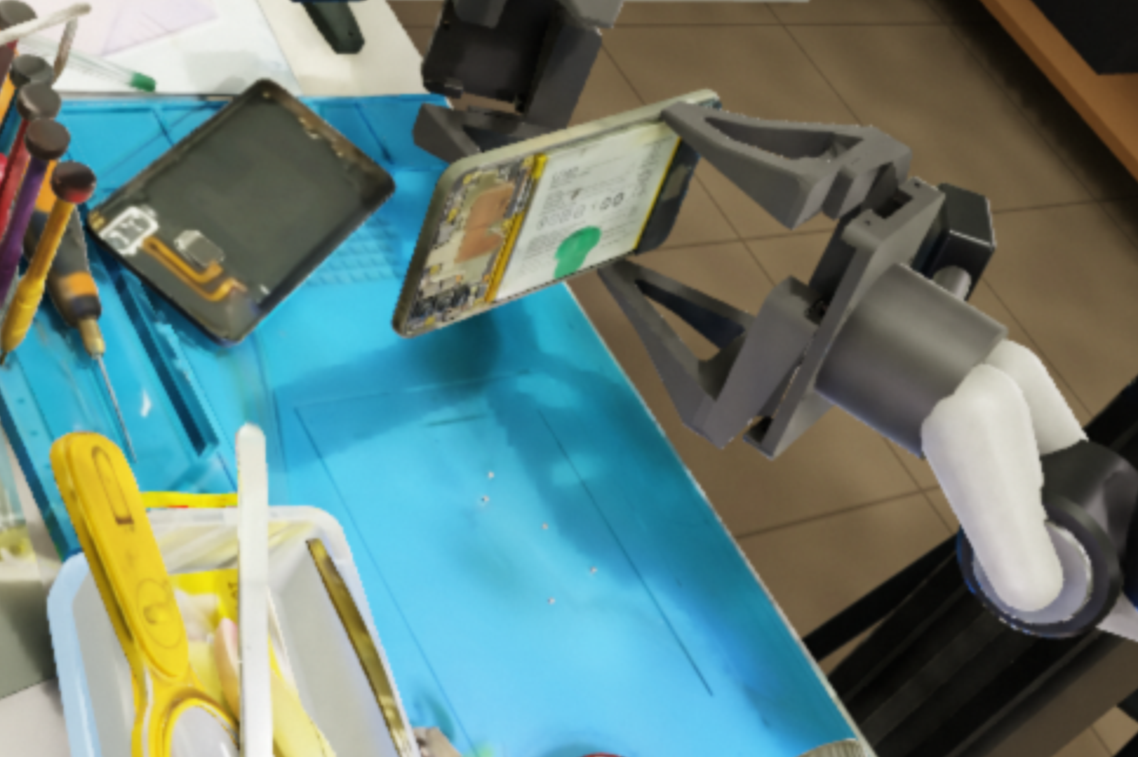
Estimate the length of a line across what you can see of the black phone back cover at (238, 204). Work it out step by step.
Actual size ≈ 8.5 cm
Edges: (177, 141), (307, 275)
Size in the image = √((307 - 177)² + (275 - 141)²) = 187 px
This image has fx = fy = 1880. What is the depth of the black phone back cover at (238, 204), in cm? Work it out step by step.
Distance from the camera = focal length × actual size / size in the image = 1880 × 8.5 / 187 = 85.5 cm
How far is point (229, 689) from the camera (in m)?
0.634
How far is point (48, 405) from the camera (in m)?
0.721
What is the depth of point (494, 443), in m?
0.815
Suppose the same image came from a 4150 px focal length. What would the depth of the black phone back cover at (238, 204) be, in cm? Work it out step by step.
Distance from the camera = focal length × actual size / size in the image = 4150 × 8.5 / 187 = 188.6 cm
